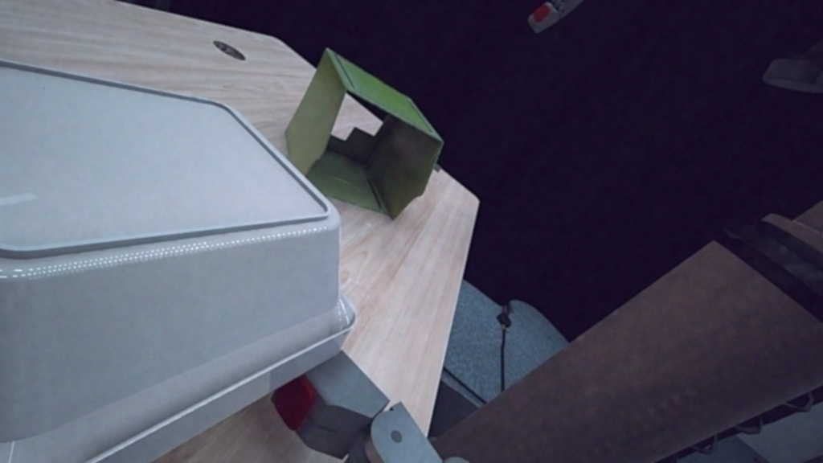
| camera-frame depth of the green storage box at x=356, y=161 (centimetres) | 55.1 |
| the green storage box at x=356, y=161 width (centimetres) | 19.2 |
